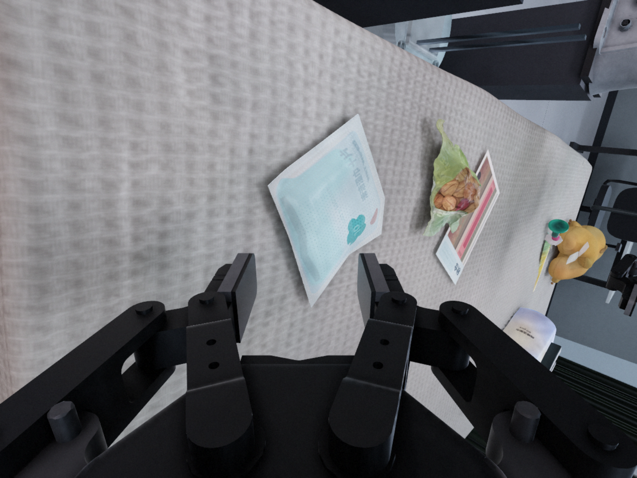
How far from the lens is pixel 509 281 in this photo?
66.1cm

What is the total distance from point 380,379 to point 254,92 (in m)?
0.16

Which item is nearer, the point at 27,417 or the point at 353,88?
the point at 27,417

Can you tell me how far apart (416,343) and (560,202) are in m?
0.85

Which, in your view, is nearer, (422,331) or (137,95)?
(422,331)

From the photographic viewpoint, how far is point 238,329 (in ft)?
0.44

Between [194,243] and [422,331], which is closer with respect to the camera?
[422,331]

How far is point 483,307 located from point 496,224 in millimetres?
147

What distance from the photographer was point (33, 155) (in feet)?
0.42

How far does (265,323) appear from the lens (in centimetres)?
23.7

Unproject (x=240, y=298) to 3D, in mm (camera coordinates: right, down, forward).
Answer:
(-29, 22, 135)

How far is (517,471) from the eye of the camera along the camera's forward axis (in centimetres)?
7.3

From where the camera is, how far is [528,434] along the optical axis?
7.8 cm

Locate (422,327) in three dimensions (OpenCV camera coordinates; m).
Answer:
(0.033, 0.028, 0.115)

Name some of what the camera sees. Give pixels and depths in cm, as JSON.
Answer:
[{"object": "yellow feather shuttlecock toy", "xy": [553, 225], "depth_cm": 74.2}, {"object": "yellow plush toy", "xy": [576, 261], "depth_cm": 85.8}, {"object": "white green packet", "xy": [317, 205], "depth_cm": 22.1}]

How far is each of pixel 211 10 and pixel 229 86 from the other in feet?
0.10

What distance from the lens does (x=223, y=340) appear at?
93 mm

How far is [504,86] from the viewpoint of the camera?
29.30 inches
